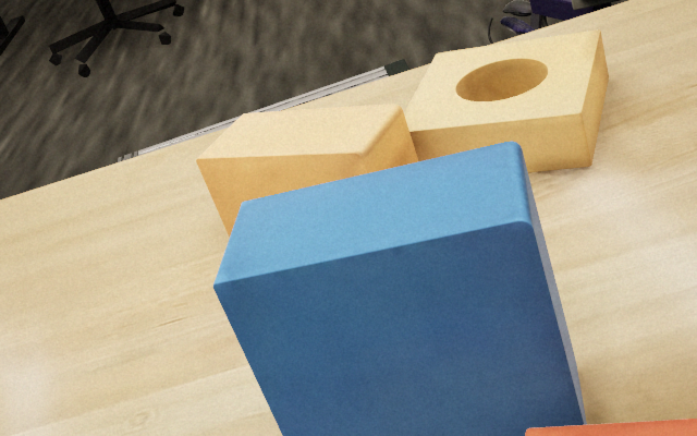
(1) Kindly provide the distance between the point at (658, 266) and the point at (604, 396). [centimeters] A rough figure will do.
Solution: ~6 centimeters
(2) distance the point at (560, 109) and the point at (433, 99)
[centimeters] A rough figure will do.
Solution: ~6 centimeters
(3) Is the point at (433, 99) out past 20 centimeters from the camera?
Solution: yes
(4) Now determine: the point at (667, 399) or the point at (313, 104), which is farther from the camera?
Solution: the point at (313, 104)
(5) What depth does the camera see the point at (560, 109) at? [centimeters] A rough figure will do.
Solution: ~36 centimeters
